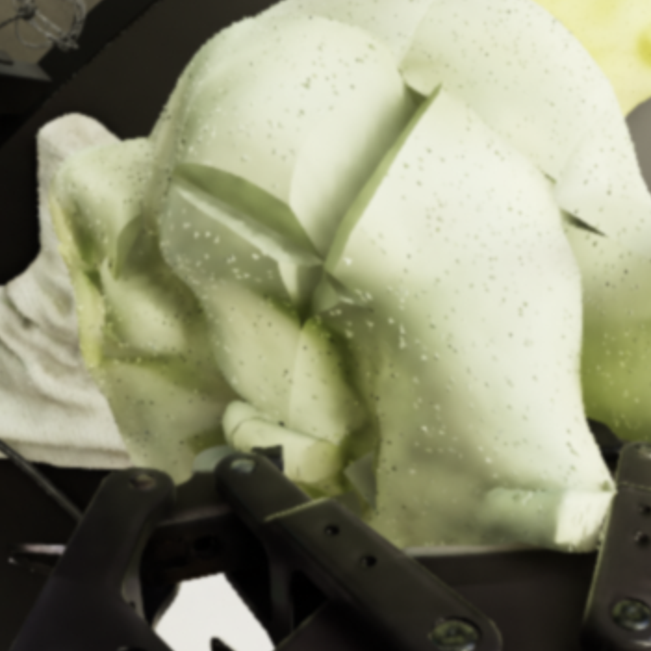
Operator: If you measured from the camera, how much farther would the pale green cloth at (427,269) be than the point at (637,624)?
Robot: 50 millimetres
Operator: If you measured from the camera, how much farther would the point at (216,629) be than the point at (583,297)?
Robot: 305 millimetres
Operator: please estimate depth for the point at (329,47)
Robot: 128 millimetres
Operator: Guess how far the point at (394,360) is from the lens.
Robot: 126 millimetres
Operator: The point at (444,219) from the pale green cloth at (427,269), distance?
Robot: 11 millimetres
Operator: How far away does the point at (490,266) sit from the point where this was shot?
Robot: 119 millimetres
